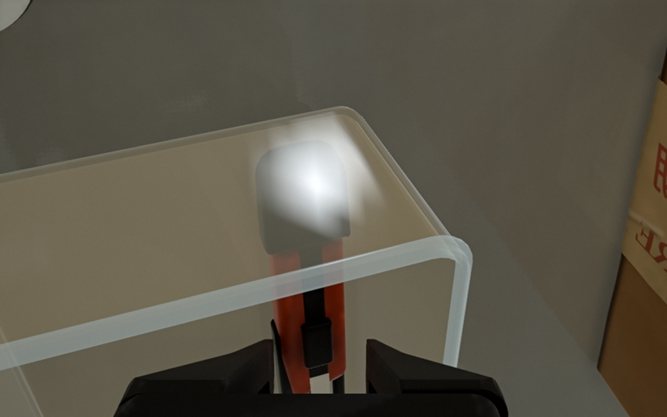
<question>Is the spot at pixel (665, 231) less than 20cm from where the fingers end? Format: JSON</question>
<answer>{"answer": true}</answer>
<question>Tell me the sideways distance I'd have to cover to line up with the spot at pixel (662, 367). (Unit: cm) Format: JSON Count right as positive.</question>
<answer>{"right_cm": 11.6}</answer>
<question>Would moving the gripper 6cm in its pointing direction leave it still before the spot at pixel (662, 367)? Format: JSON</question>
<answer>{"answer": false}</answer>
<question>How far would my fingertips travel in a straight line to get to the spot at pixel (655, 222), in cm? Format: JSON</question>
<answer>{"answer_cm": 11.2}</answer>
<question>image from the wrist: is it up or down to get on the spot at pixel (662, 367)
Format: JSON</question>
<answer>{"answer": "down"}</answer>
